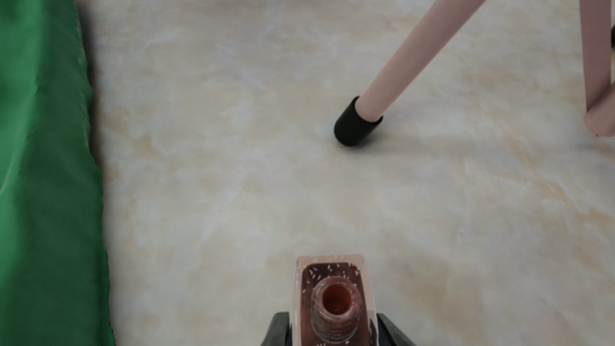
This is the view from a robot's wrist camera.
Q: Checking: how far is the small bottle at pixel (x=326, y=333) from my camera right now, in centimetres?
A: 10.0 cm or so.
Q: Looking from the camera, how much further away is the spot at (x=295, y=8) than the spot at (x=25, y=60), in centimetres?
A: Roughly 10.0 cm.
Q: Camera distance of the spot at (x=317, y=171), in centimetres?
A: 24.2 cm, roughly.
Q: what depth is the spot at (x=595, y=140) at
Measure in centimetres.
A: About 26.0 cm.
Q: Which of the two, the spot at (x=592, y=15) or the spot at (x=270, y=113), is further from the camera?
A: The more distant is the spot at (x=270, y=113).
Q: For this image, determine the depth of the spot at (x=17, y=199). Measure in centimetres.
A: I'd estimate 16.6 cm.
